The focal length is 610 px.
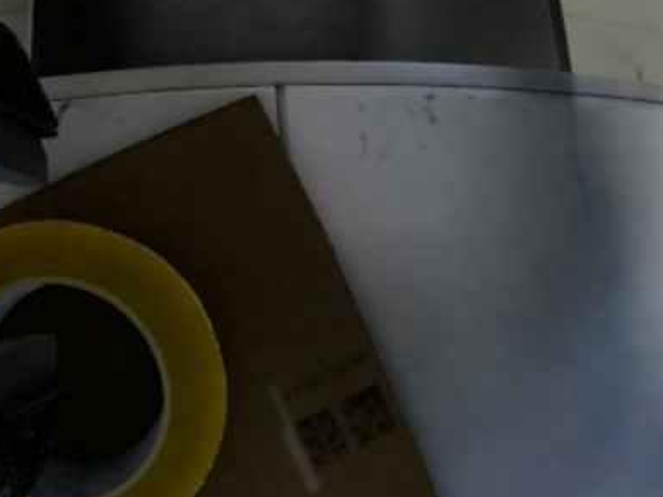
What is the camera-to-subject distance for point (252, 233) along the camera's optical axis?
24.4cm

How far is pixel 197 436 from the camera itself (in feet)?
0.634

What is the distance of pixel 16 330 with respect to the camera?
0.724 feet

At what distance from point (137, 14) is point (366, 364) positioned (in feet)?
1.366

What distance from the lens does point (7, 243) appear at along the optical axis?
180mm

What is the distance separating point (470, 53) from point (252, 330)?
44.7cm

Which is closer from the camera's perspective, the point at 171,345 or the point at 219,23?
the point at 171,345

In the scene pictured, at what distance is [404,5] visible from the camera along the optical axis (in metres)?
0.570

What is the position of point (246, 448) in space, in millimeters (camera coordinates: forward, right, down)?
(241, -35, 83)

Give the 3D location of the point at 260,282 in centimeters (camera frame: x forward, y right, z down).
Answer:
(24.4, -2.9, 1.4)

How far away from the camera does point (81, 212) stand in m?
0.229

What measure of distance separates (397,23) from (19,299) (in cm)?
46.3

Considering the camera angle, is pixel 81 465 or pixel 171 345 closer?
pixel 171 345

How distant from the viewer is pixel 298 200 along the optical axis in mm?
249

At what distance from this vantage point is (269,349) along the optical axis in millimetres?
244

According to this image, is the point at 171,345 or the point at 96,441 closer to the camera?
the point at 171,345

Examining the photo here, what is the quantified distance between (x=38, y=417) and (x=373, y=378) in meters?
0.146

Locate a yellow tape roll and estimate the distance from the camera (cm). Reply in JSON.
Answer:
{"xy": [7, 263], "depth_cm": 18.0}
